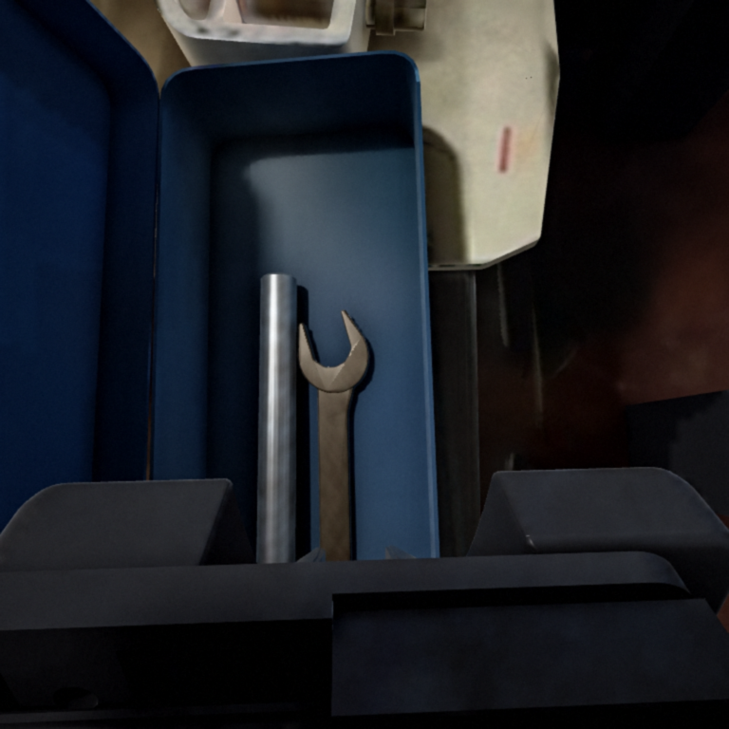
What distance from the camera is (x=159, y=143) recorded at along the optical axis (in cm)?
17.3

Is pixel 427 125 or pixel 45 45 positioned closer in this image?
pixel 45 45

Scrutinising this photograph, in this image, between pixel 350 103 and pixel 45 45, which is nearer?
pixel 45 45

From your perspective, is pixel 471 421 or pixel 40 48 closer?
pixel 40 48

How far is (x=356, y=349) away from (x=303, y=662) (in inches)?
6.09

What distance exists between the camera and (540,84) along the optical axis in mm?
213

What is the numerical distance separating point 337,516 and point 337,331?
0.227ft

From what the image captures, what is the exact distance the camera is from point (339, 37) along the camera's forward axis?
0.184 meters

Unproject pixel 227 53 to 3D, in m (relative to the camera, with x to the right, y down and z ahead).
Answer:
(-0.051, -0.116, 0.195)

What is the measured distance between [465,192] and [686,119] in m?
0.890

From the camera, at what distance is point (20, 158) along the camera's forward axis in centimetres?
14.5

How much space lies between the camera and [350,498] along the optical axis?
195 millimetres

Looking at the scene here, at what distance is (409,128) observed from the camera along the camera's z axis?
0.678ft

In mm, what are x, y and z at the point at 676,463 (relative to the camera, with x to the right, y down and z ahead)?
(416, 132, 698)

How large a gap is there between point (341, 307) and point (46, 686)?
0.171m

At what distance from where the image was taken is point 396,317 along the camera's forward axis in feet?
0.662

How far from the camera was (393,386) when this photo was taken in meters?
0.199
